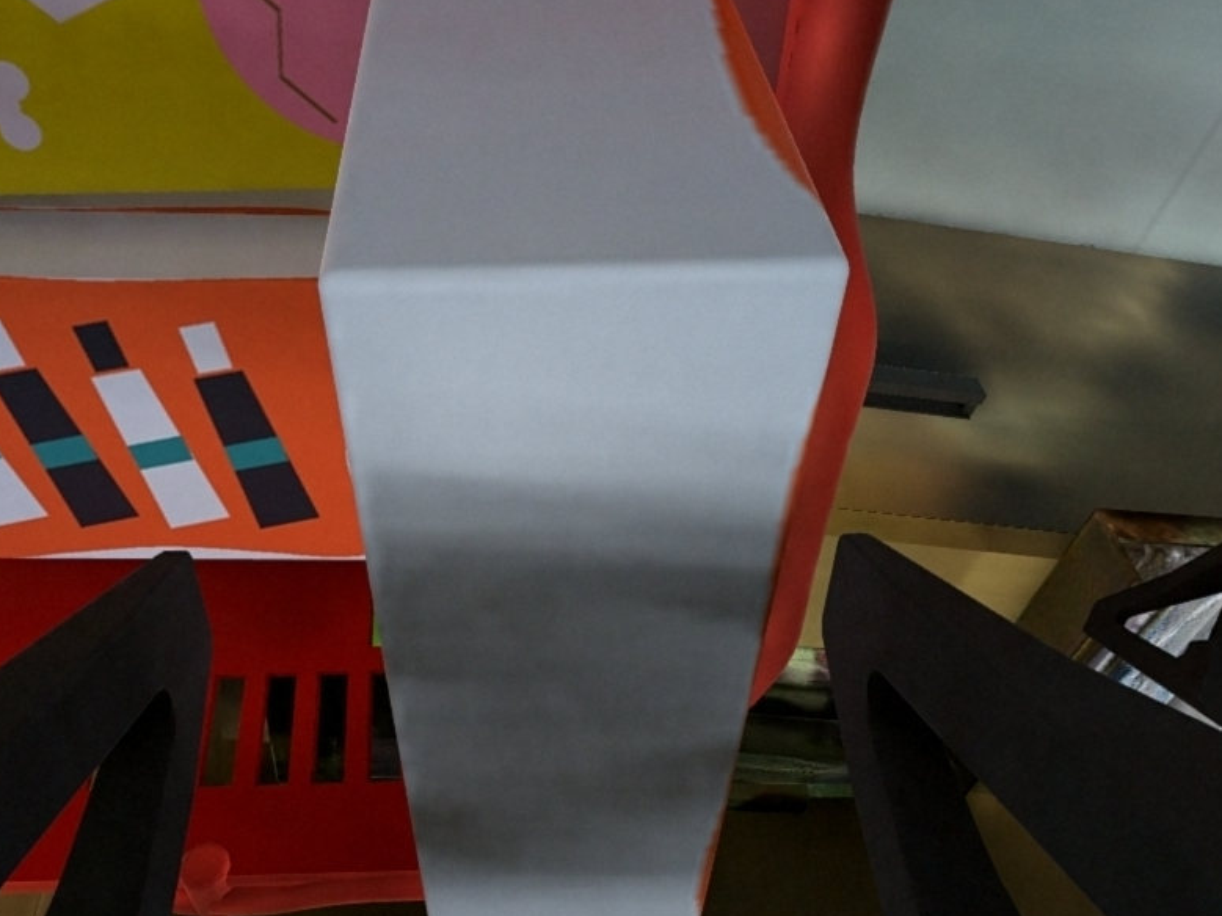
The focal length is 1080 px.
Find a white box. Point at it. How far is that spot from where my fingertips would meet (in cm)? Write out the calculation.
Where the fingertips would meet: at (516, 585), depth ≈ 11.7 cm
White box: at (601, 118), depth ≈ 8.6 cm
Ahead = object depth − fingertip depth = 8.6 − 11.7 = -3.1 cm
Right of the fingertips ≈ 0.7 cm
Down from the fingertips ≈ -4.0 cm
Distance = √(ahead² + right² + down²) = √((-3.1)² + 0.7² + (-4.0)²) = 5.1 cm
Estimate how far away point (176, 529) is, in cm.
35.2
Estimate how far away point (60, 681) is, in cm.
8.2
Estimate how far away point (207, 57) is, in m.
0.272
